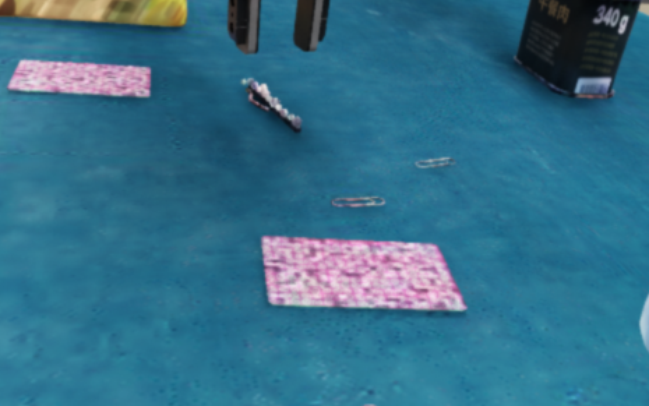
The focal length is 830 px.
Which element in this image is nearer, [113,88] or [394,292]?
[394,292]

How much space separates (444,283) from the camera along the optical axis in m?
0.38

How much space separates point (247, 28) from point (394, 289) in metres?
0.21

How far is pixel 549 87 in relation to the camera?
0.66 m

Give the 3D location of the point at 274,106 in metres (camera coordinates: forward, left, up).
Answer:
(0.548, 0.033, 0.063)

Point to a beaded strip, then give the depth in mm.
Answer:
(251, 88), 575 mm

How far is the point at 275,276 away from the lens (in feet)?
1.21

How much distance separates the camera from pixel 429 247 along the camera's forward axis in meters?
0.41

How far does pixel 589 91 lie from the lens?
655mm

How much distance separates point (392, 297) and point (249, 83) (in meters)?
0.26

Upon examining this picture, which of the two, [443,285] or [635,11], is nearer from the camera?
[443,285]

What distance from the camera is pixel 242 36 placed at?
51.1 cm

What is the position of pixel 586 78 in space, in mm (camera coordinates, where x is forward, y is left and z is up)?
(649, -203, 96)

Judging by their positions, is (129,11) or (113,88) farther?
(129,11)

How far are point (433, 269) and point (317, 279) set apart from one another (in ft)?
0.19

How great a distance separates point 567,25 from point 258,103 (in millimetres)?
259

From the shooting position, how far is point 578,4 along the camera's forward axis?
24.95 inches

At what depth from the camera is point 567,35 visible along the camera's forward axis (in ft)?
2.12
